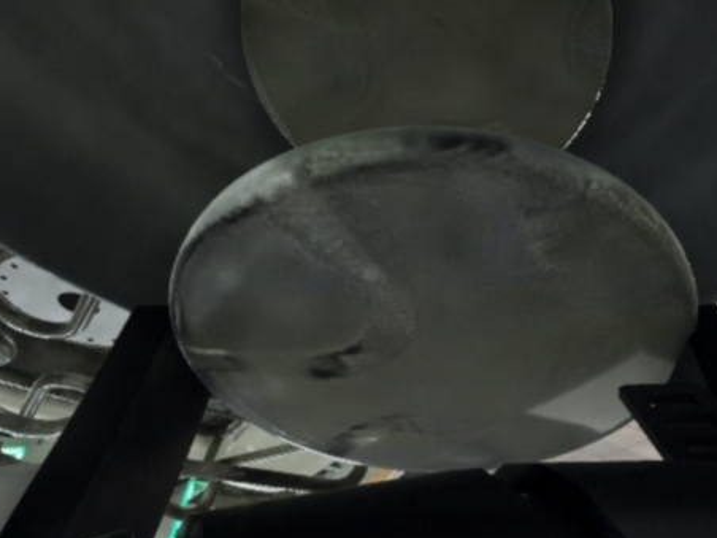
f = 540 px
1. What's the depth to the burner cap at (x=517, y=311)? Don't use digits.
three inches
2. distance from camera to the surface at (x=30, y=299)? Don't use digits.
eleven inches
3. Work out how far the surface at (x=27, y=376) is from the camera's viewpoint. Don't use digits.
fourteen inches
